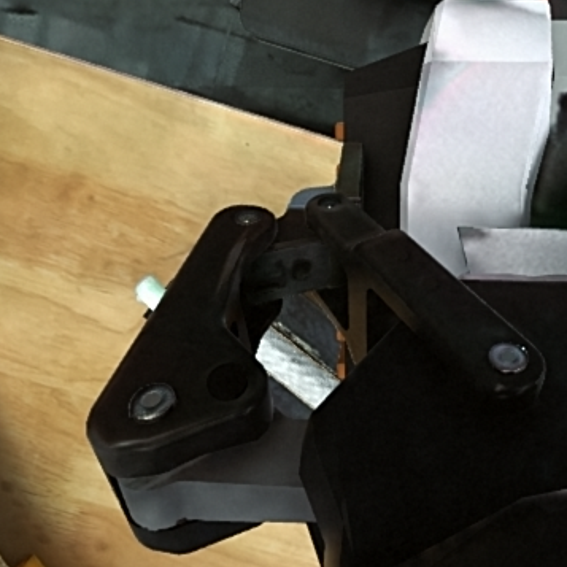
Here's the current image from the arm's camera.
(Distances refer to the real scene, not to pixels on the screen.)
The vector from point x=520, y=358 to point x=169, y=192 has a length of 0.299 meters.
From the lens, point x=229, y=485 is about 0.075 meters away.
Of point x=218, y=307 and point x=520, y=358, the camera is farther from point x=218, y=307.
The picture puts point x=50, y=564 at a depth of 0.444 meters.
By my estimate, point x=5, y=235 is 0.367 meters from the camera.
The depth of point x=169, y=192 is 0.333 meters.
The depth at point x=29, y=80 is 0.328 meters.
